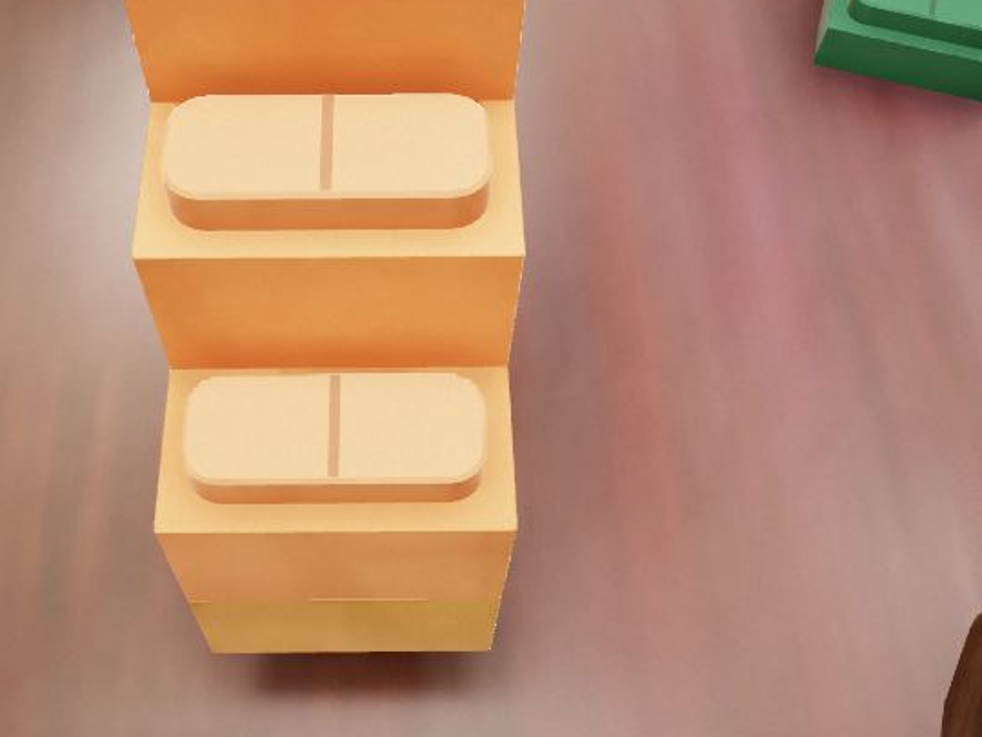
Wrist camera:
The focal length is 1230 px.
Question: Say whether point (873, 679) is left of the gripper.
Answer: no

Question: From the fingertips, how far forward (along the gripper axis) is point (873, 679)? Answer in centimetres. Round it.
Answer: About 5 centimetres along the axis.

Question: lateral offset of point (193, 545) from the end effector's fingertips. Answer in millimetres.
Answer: Roughly 12 millimetres left for point (193, 545).

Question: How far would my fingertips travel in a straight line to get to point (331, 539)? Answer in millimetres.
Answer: That's about 16 millimetres.

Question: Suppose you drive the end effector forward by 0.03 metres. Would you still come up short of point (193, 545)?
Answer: no

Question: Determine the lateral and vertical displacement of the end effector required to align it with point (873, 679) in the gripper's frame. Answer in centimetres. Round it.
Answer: It's 7 centimetres right and 5 centimetres down.

